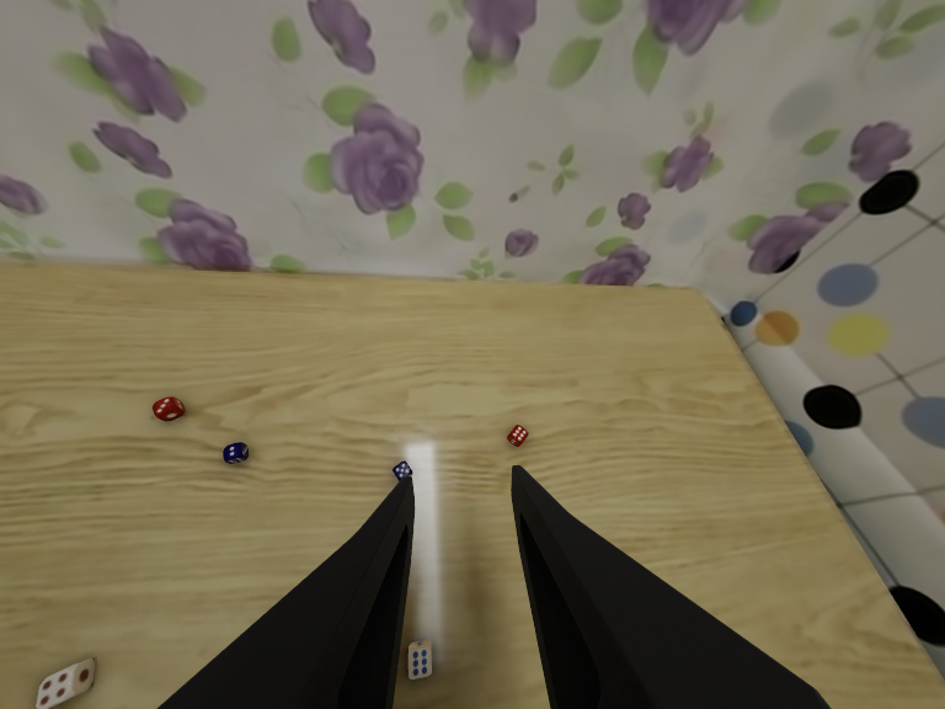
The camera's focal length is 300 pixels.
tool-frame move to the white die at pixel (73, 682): 21 cm to the left, 14 cm down, 1 cm forward.
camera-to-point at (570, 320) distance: 36 cm.
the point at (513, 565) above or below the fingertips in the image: Below.
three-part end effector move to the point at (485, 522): 2 cm to the right, 13 cm down, 9 cm forward.
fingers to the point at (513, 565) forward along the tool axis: 7 cm.
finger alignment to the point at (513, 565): 4 cm to the right, 15 cm down.
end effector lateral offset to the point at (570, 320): 14 cm to the right.
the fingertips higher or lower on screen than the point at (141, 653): Higher.
